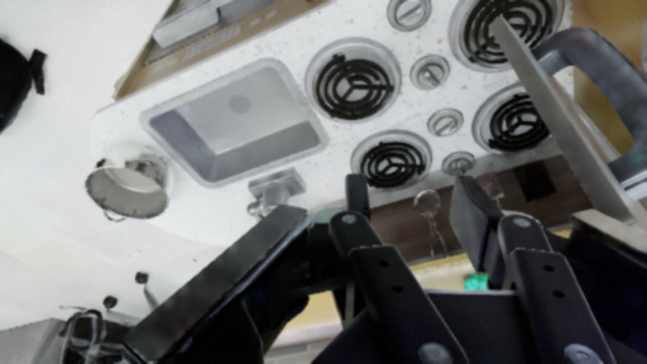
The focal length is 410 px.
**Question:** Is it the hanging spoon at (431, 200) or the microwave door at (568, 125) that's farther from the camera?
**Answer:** hanging spoon

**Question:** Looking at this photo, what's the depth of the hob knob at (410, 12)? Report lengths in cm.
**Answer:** 48.1

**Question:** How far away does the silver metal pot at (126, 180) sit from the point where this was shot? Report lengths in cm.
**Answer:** 71.4

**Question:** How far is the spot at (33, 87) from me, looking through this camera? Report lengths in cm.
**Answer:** 124.5

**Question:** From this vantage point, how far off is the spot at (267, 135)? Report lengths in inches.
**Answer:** 28.5

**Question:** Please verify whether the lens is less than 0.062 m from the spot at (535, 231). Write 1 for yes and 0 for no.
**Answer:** 0

